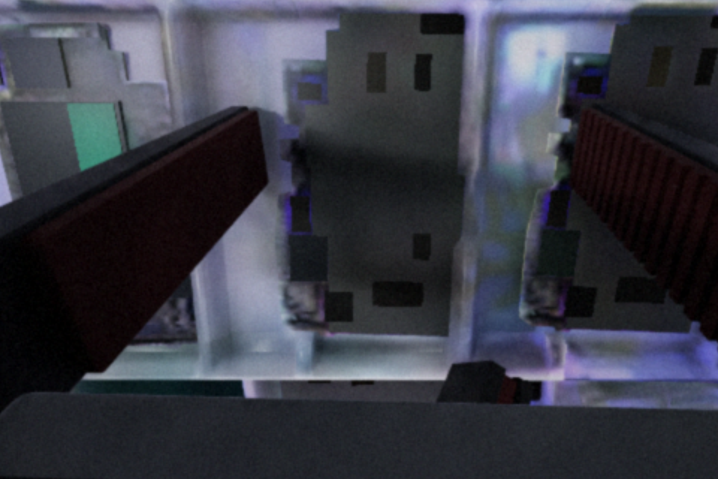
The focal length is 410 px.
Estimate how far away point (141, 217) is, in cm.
6.3
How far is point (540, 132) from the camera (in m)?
0.115
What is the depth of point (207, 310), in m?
0.121
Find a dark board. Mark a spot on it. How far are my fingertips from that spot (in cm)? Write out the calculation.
Where the fingertips would meet: at (416, 133), depth ~ 12.3 cm
Dark board: at (397, 165), depth ~ 11.4 cm
Forward = object depth - fingertip depth = 11.4 - 12.3 = -0.9 cm
Right of the fingertips ~ -0.6 cm
Down from the fingertips ~ 1.0 cm
Distance = sqrt(forward**2 + right**2 + down**2) = sqrt((-0.9)**2 + (-0.6)**2 + 1.0**2) = 1.5 cm
